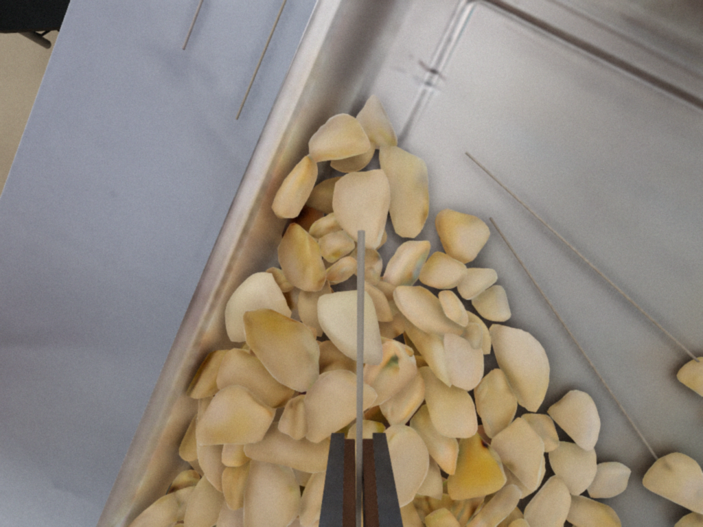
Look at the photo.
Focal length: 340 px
estimated depth of the spot at (636,498) - 22.1cm.
the skewer near (359,396) z-depth - 8.0cm.
deeper of the food slice near (303,251) and the spot at (607,495) - The spot at (607,495).
real distance the spot at (629,86) to the food slice near (303,251) - 20.2cm.
farther target (the spot at (353,396), the spot at (102,453)) - The spot at (102,453).
the spot at (629,86) range from camera - 19.1cm.
the skewer near (359,396) / the spot at (638,366) distance - 22.0cm.
